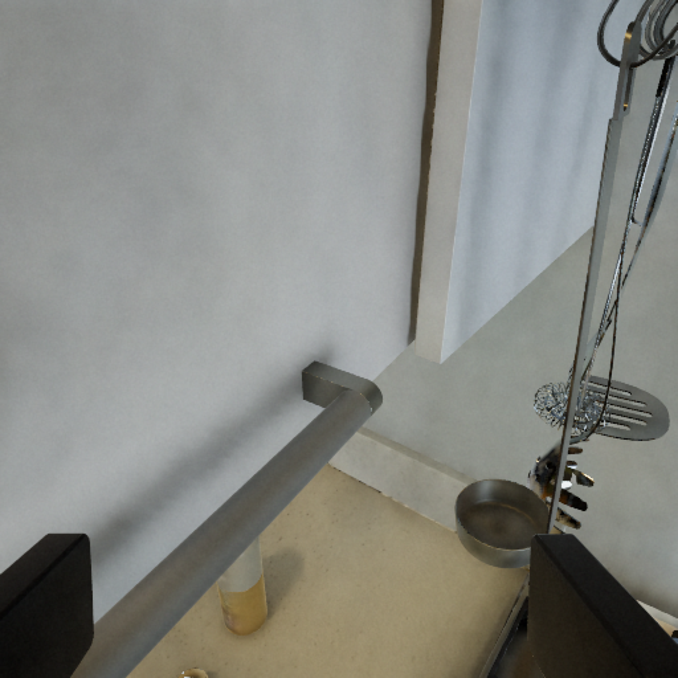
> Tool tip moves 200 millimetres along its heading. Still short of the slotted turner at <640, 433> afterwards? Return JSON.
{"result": true}
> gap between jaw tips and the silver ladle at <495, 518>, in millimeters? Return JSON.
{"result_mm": 276}
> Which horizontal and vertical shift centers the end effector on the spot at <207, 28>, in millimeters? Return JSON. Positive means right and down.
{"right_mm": -31, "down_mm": -124}
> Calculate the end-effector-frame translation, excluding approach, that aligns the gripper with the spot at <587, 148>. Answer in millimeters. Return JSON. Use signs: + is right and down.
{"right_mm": 204, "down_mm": -162}
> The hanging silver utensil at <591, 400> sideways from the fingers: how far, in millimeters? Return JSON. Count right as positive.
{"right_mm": 182}
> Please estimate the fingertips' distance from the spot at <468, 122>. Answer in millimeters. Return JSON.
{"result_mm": 220}
